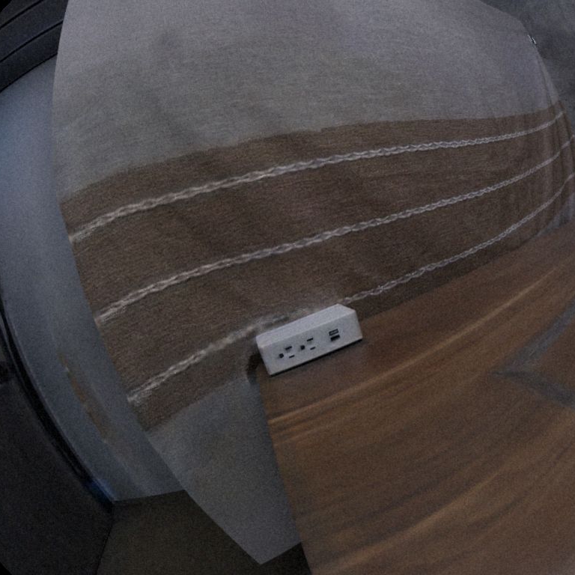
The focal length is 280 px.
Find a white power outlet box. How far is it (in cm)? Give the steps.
Pixel: (320, 343)
Opposite edges: (262, 357), (357, 319)
Apparent size = sqrt((357 - 262)**2 + (357 - 319)**2) = 102 px
Real size ~ 13.8 cm
Depth = focal length * real size / apparent size = 280 * 13.8 / 102 = 37.9 cm
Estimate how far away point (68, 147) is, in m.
0.26
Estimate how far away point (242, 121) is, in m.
0.34
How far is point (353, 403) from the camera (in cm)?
25.7
